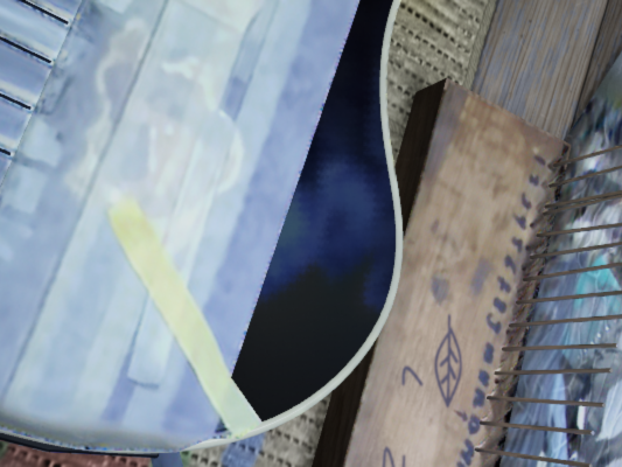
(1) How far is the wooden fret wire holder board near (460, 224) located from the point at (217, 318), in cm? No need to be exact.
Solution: Roughly 16cm
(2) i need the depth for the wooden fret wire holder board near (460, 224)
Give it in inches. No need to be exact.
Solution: Roughly 15in
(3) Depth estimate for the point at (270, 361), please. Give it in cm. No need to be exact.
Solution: Roughly 24cm
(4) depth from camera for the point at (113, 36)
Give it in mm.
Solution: Roughly 234mm
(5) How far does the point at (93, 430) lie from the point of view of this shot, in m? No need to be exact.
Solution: Roughly 0.22m
